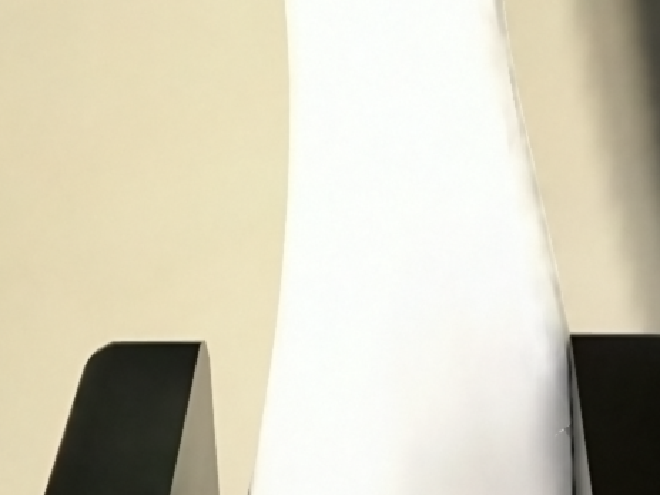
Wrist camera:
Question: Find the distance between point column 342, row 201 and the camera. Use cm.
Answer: 8.7

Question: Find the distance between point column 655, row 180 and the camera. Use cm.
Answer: 20.0

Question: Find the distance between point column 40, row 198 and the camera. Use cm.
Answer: 24.8

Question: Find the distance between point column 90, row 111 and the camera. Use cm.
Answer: 25.1

